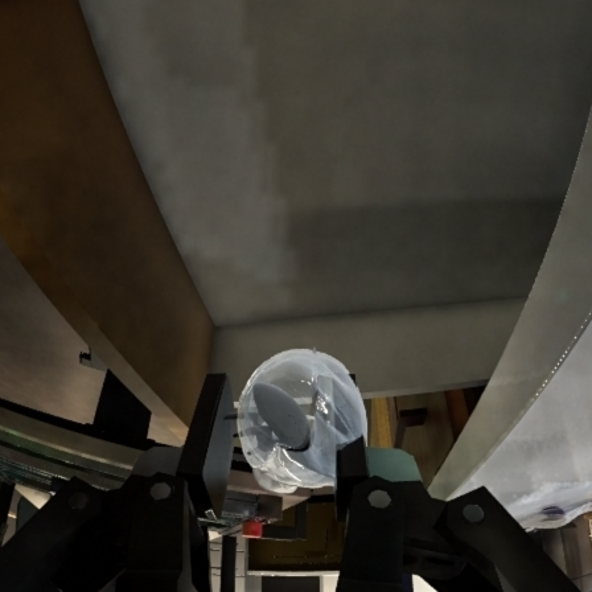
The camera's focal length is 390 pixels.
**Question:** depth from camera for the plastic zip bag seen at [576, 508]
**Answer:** 41.0cm.

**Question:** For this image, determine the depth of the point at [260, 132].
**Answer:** 23.6cm.

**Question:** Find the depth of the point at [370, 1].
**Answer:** 17.1cm.

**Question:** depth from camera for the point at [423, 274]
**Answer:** 33.0cm.

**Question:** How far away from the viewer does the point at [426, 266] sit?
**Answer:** 32.3cm.

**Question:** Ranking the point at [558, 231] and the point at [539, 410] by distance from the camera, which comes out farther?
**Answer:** The point at [539, 410].

